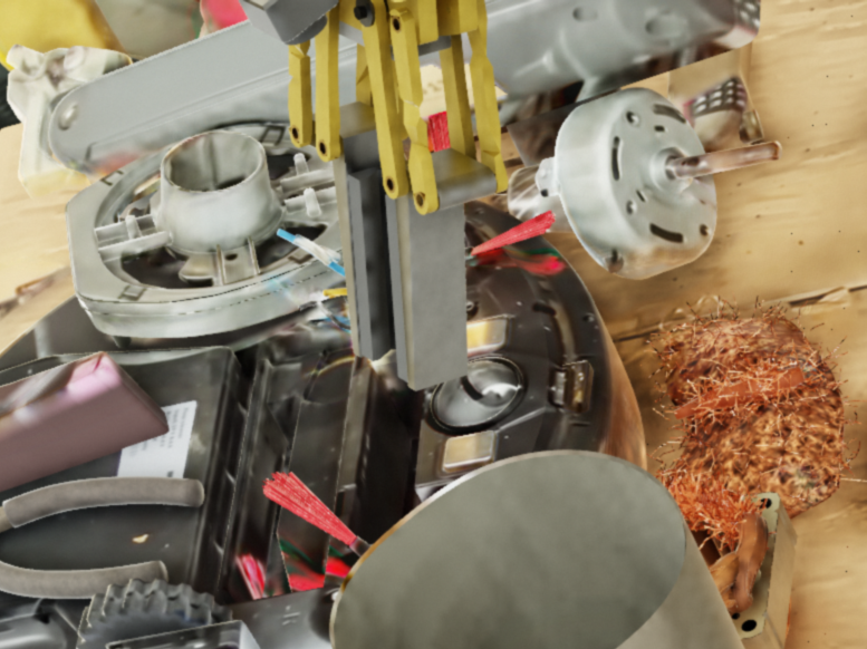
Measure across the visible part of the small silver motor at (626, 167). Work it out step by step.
Real span ≈ 8.2 cm
Edges: (560, 129), (716, 220)
Span in pixels = √((716 − 560)² + (220 − 129)²) = 181 px
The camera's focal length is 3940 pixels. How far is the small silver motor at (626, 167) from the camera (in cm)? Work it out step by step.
Depth = focal length × real span / span in pixels = 3940 × 8.2 / 181 = 178.5 cm
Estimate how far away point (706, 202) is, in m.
1.710
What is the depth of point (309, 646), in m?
1.540
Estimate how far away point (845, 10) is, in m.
1.801
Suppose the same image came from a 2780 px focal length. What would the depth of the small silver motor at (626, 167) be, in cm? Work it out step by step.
Depth = focal length × real span / span in pixels = 2780 × 8.2 / 181 = 125.9 cm
